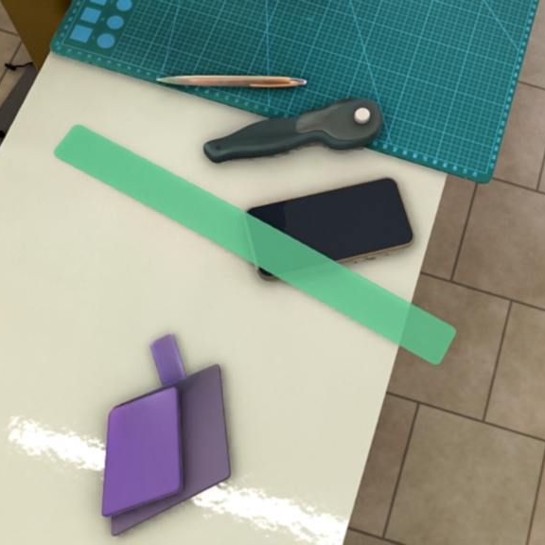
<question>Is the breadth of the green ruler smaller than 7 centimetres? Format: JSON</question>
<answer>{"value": true}</answer>
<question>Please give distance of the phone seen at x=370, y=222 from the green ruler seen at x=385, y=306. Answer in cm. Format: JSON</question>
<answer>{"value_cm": 8.2}</answer>
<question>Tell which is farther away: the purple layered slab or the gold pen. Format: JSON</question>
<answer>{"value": "gold pen"}</answer>
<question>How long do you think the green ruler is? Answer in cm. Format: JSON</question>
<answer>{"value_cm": 40.5}</answer>
